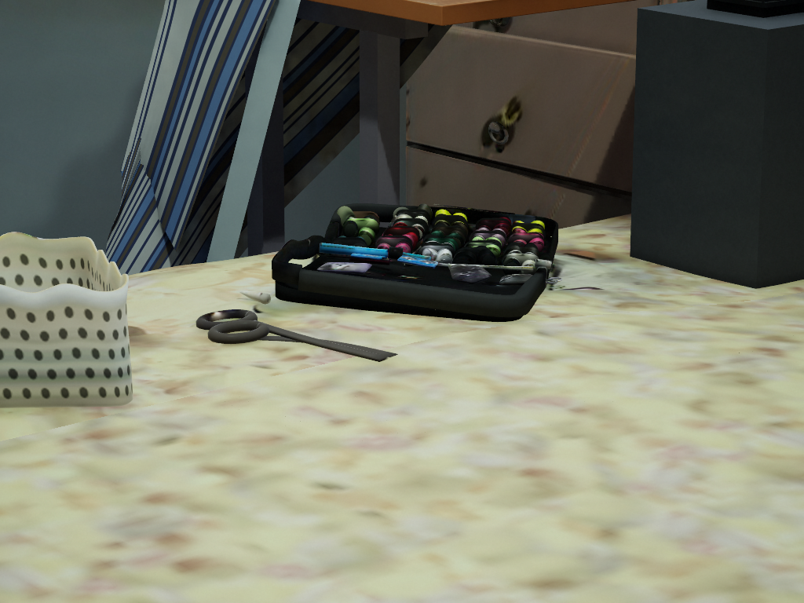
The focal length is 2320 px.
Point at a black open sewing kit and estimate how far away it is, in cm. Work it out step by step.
Location: (490, 268)
Edge pixels: (282, 246), (549, 271)
Span in the image = √((549 − 282)² + (271 − 246)²) = 268 px
Real span ≈ 21.3 cm
Distance = focal length × real span ÷ span in the image = 2320 × 21.3 ÷ 268 = 184.4 cm
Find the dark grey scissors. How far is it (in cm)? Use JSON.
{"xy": [217, 335], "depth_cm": 156.6}
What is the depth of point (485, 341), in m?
1.575
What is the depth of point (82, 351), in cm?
140.6
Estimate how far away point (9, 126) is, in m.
2.801
